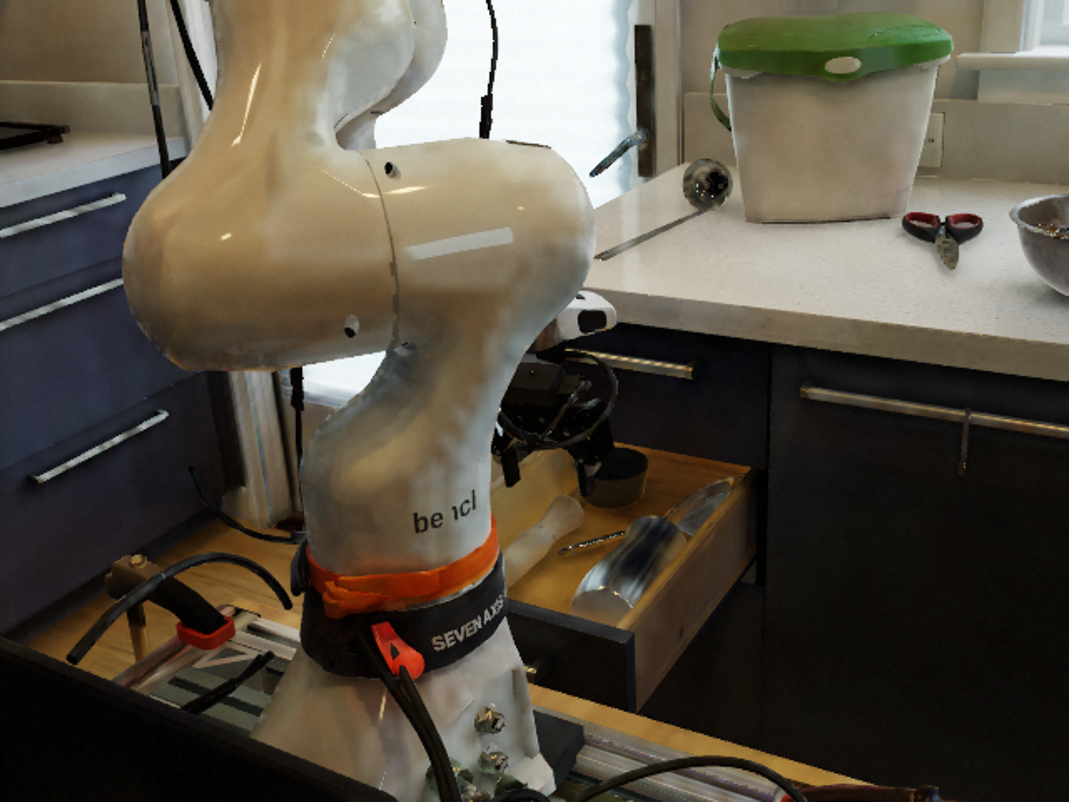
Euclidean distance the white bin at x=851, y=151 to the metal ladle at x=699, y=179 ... 0.23 m.
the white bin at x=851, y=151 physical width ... 0.28 m.
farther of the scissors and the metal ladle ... The metal ladle.
